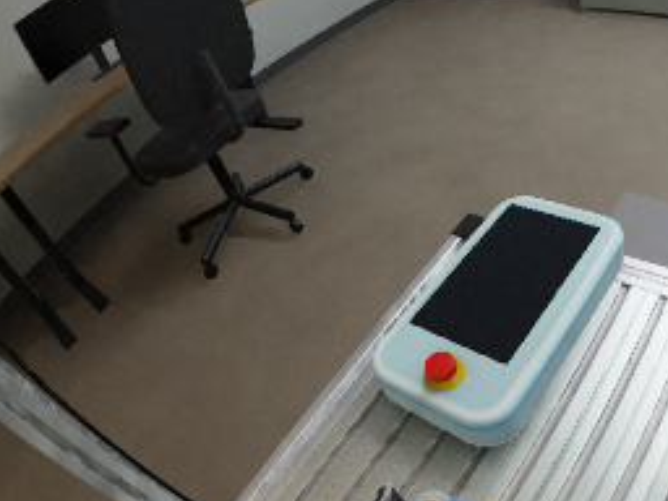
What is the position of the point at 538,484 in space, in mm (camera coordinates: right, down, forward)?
(156, 183, 360)

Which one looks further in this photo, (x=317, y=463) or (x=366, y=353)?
(x=366, y=353)

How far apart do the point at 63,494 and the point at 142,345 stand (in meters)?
0.613

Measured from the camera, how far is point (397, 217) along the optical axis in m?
1.805

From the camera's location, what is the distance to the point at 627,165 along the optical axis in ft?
5.140

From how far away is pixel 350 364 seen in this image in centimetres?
53.2

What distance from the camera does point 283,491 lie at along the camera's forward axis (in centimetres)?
45.3

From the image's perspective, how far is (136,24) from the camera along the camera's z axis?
1.372m

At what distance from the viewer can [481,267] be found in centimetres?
49.3

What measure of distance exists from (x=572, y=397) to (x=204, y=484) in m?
1.175

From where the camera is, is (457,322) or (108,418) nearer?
(457,322)

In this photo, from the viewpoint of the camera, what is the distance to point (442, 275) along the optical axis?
19.94 inches

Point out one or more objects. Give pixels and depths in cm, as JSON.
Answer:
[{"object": "teach pendant", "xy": [473, 364], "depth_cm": 41.6}]

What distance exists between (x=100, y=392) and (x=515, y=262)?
174.4 centimetres

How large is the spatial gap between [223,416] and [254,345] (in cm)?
25.1

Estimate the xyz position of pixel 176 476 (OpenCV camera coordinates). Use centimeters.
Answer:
(-47.4, 61.3, 136.5)

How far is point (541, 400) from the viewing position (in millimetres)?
413

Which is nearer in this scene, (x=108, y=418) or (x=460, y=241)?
(x=460, y=241)
